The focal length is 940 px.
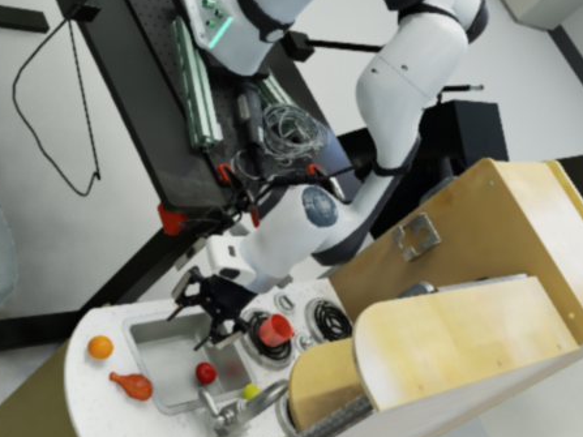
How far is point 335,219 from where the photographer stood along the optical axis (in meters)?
1.407

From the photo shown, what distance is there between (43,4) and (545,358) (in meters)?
1.992

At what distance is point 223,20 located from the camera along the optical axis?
6.038ft

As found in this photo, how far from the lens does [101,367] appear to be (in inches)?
59.41

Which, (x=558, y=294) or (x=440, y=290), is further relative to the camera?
(x=558, y=294)

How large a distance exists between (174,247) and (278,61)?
499 mm

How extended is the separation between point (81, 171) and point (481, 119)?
1.431m

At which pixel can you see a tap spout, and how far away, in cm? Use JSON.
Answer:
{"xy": [275, 389], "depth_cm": 146.7}

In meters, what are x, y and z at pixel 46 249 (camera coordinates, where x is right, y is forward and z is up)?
(-0.623, 2.344, -0.079)

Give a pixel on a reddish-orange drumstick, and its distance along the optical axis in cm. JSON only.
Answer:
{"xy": [136, 386], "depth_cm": 150.2}

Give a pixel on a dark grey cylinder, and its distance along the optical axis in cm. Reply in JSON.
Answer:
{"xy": [247, 112], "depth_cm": 186.1}

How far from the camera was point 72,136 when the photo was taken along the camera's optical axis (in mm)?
2651

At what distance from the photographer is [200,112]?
5.742ft

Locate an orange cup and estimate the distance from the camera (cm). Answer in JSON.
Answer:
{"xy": [274, 333], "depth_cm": 175.4}

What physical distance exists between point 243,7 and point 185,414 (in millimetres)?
781

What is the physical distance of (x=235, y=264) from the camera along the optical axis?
1.420 meters

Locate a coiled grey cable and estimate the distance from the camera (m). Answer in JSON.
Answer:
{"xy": [292, 108], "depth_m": 1.941}

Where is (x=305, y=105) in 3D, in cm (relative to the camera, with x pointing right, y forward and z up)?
(3.1, 212.6, 25.5)

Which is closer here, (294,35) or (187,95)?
(187,95)

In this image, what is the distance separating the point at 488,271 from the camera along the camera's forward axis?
5.967 feet

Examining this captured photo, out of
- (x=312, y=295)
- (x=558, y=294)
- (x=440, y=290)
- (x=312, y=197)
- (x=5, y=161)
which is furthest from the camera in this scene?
(x=5, y=161)

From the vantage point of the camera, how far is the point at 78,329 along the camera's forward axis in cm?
152.3
